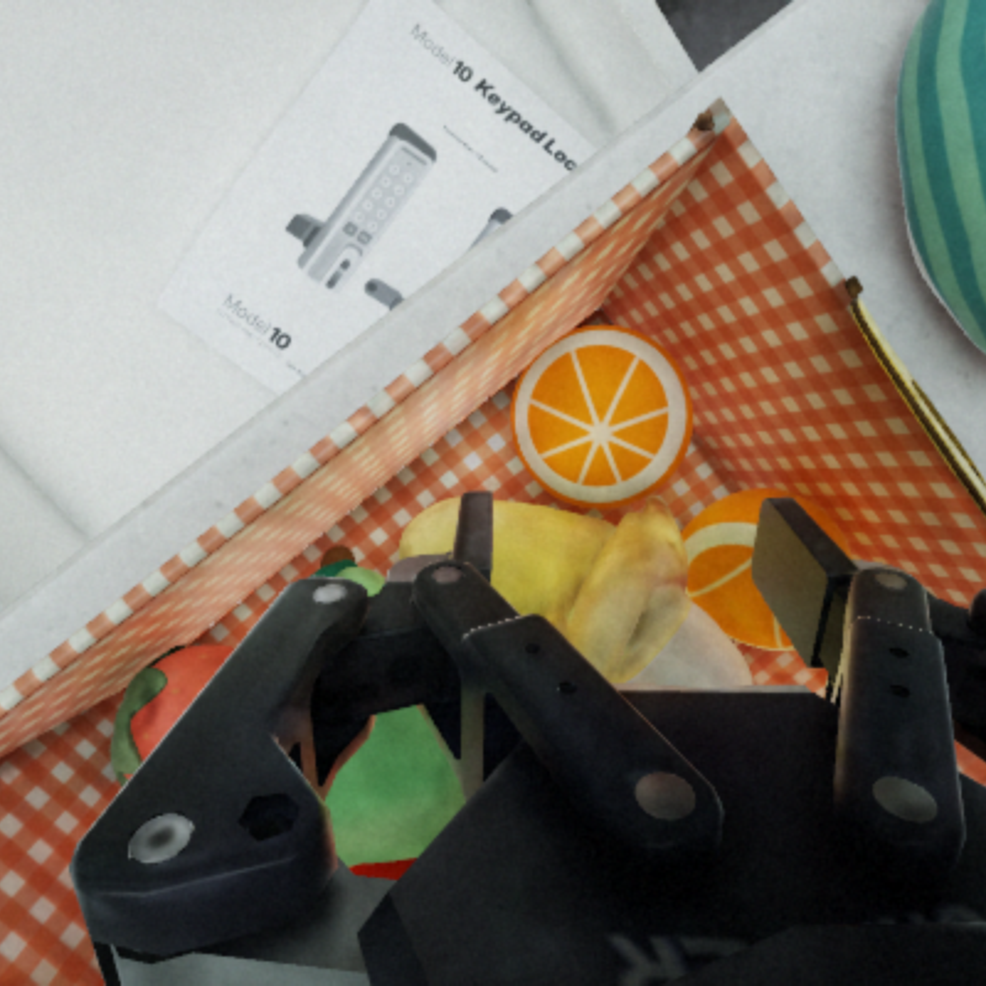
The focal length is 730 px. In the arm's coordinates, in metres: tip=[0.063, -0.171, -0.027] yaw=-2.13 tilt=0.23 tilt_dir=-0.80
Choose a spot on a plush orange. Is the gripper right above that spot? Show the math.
Plush orange: pixel (615, 440)
Where the gripper would land: (586, 487)
Gap right in the image ≈ 0.007 m
Gap up in the image ≈ 0.015 m
Image right, in the arm's axes = (cos(yaw), sin(yaw)) = (cos(-2.13), sin(-2.13)) = (-0.531, -0.848)
Image up, in the arm's axes = (-sin(yaw), cos(yaw)) = (0.848, -0.531)
Move = gap right × image right + gap up × image up = 0.007 × (-0.531, -0.848) + 0.015 × (0.848, -0.531) = (0.009, -0.014) m
Goal = tip + move = (0.063, -0.171) + (0.009, -0.014) = (0.072, -0.185) m
Length of the move = √(0.009² + (-0.014)²) = 0.017 m
Lined up (within 0.02 m)? 0.017 < 0.02, so yes
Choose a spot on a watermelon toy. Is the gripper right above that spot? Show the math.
Watermelon toy: pixel (965, 70)
Where the gripper would land: (586, 487)
Gap right in the image ≈ 0.108 m
Gap up in the image ≈ 0.125 m
Image right, in the arm's axes = (cos(yaw), sin(yaw)) = (cos(-2.13), sin(-2.13)) = (-0.531, -0.848)
Image up, in the arm's axes = (-sin(yaw), cos(yaw)) = (0.848, -0.531)
Move = gap right × image right + gap up × image up = 0.108 × (-0.531, -0.848) + 0.125 × (0.848, -0.531) = (0.049, -0.158) m
Goal = tip + move = (0.063, -0.171) + (0.049, -0.158) = (0.112, -0.329) m
Length of the move = √(0.049² + (-0.158)²) = 0.165 m
Lined up (within 0.02 m)? 0.165 ≥ 0.02, so no
